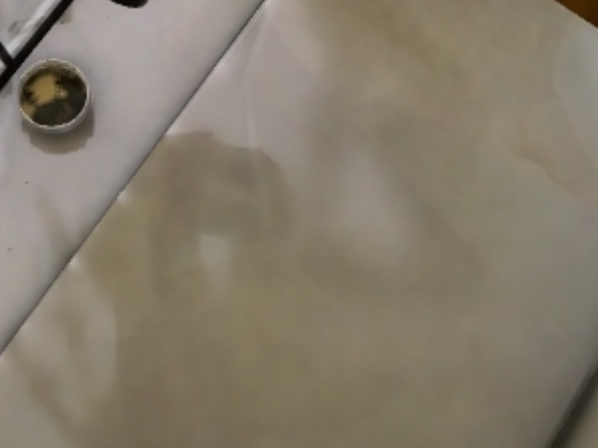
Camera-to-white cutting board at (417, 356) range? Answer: About 66.7 centimeters
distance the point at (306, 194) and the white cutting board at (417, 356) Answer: About 11.4 centimeters
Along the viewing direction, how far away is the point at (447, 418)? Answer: About 66.3 centimeters
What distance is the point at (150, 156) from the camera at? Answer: About 67.3 centimeters
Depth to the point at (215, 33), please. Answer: About 70.6 centimeters
